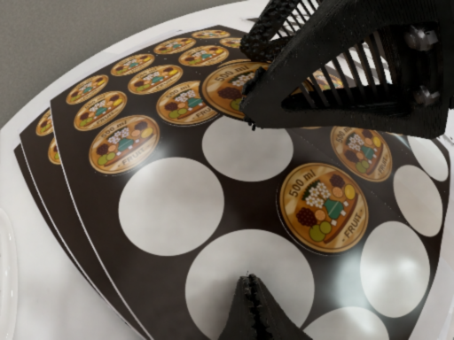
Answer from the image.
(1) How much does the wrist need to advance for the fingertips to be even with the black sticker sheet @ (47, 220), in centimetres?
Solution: Approx. 2.6cm
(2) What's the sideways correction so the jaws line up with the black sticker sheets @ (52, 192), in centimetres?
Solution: 14.2cm to the left
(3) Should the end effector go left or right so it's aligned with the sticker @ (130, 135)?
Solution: Left
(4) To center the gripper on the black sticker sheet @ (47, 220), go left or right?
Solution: Left
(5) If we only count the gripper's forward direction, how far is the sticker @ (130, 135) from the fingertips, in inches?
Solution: Approx. 3.2in
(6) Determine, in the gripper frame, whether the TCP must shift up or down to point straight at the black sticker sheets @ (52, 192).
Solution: Up
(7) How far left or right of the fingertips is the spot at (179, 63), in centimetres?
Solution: 6.4cm to the left
